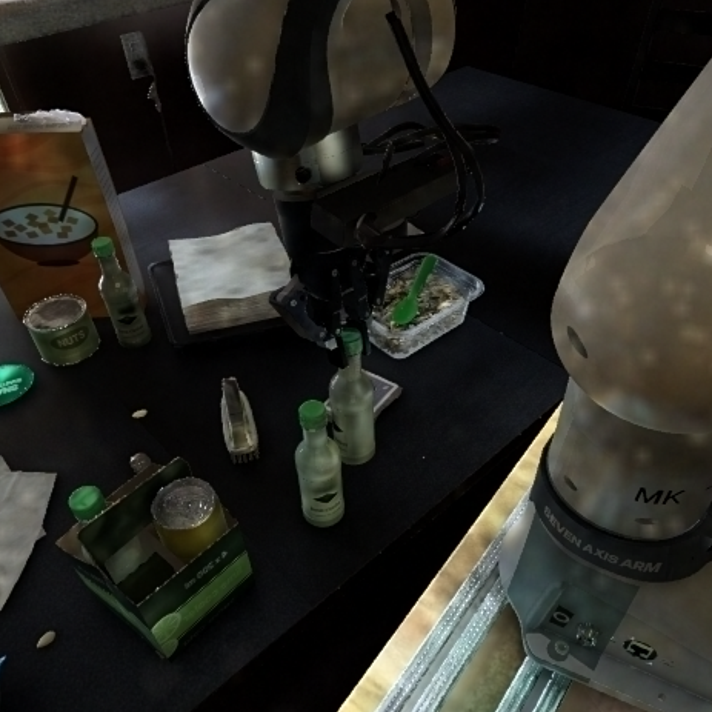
measured depth of the bottle at (328, 511) - 669 mm
measured depth of the green lid at (9, 385) - 871 mm
measured depth of the can at (194, 515) - 534 mm
measured depth of the green caddy at (166, 594) - 527 mm
